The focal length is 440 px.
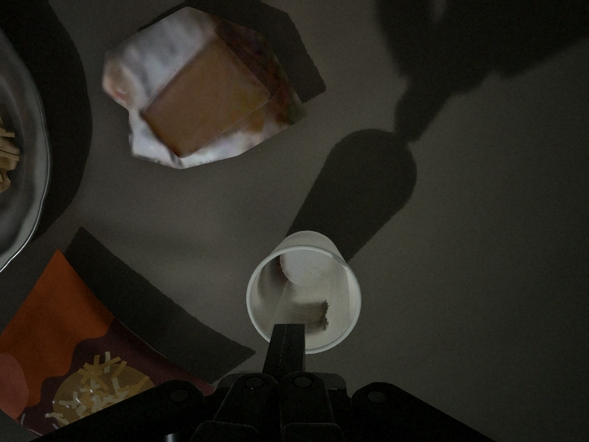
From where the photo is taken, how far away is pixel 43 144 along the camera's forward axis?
233 mm

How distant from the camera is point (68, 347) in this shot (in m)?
0.248

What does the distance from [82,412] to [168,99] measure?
18.3 cm

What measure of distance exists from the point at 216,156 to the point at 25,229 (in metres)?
0.115

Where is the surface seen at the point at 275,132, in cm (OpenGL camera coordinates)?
(-1.0, 4.6, -23.0)

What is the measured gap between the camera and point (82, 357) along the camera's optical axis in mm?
247

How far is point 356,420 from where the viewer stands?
4.05 inches

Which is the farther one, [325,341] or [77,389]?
[77,389]

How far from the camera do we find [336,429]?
3.42 inches

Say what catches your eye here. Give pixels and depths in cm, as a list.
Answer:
- wrapped snack (166, 75): 22.2 cm
- white cup (297, 262): 26.3 cm

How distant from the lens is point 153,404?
0.103 meters

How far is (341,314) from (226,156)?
101 millimetres

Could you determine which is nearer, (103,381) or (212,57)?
(212,57)

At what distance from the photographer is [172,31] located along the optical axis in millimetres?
220

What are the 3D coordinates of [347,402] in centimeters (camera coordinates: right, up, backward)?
(1.4, -4.7, -11.3)

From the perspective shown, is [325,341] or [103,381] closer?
[325,341]

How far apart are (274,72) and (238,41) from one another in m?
0.023

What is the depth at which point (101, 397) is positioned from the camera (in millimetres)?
248
